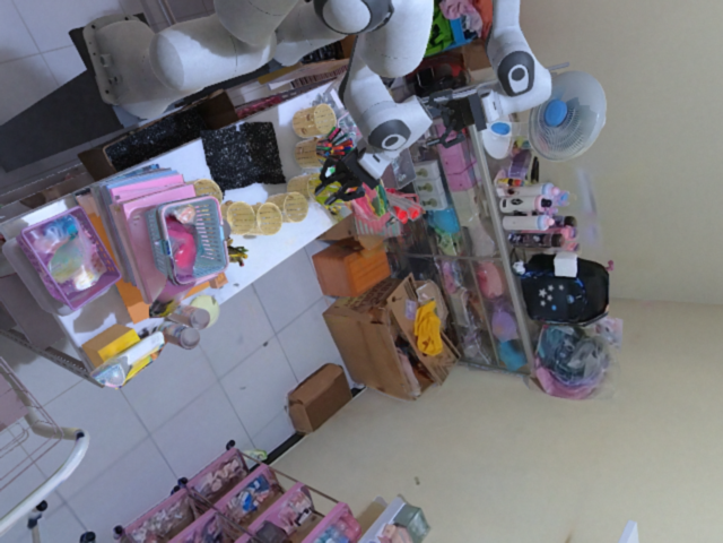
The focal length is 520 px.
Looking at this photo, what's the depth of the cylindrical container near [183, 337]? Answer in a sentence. Judging by eye, the cylindrical container near [183, 337] is 1.19 m from the camera.
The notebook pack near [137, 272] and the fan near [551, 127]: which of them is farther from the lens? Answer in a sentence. In this photo, of the notebook pack near [137, 272] and the fan near [551, 127], the more distant one is the fan.
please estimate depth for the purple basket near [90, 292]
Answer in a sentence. The z-distance from the camera to the purple basket near [90, 292] is 0.98 m.
